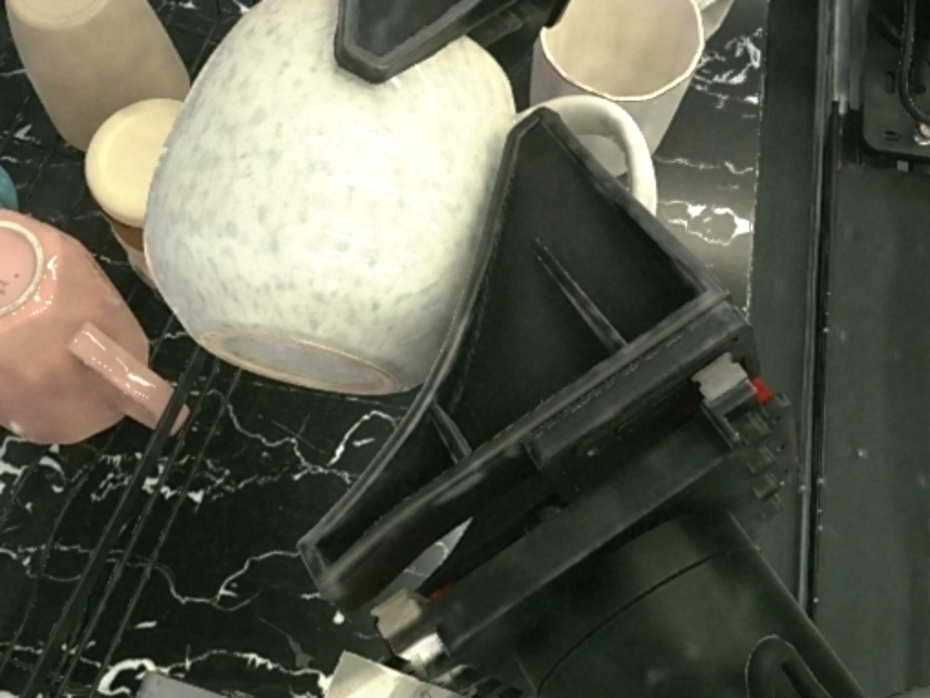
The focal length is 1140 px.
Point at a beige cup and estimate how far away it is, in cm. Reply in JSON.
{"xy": [63, 13], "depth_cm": 54.0}
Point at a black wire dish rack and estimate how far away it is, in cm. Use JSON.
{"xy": [181, 393], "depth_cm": 45.6}
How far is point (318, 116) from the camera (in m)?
0.264
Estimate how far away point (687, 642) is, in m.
0.217
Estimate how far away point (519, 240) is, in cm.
26.7
